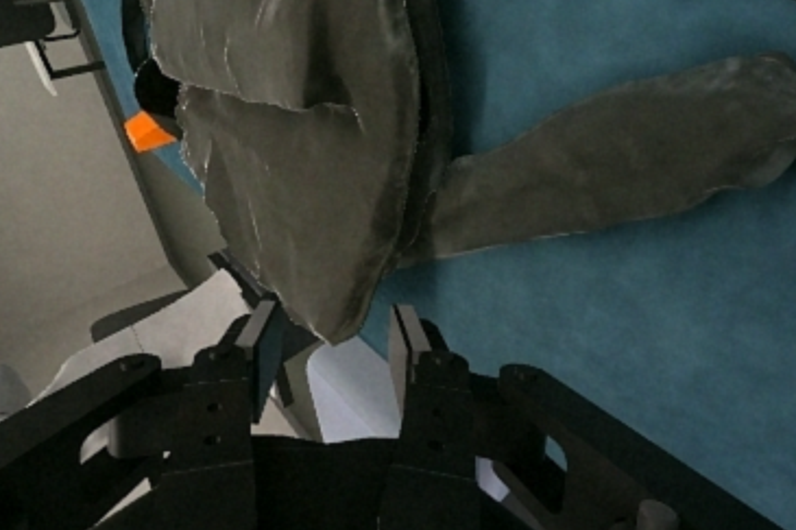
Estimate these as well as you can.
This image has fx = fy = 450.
Q: fingertip offset to pixel (452, 193) in gripper frame in centimetres? Reply in plain English.
It needs 5.2 cm right, 4.1 cm up and 6.0 cm forward.
If I want the fingers aimed exactly at pixel (304, 164), how do I shift them without going forward in centimetres? Reply in plain English.
2.0 cm left and 5.2 cm up, then it's aligned.
In the gripper frame, what's the up/down move from the current aim to pixel (384, 11) in centimetres? Reply in plain English.
10.9 cm up in the tool frame.
Left or right: where is pixel (384, 11) relative to the jaws? Reply in plain English.
Pretty sure it's right.
Along the approach axis only, how far from the fingertips to pixel (384, 11) in centimetres? Reply in plain English.
2.4 cm in the pointing direction.
Pixel (304, 164) is how far from the camera in centimetres? Reply in plain English.
I'd say 24.6 cm.
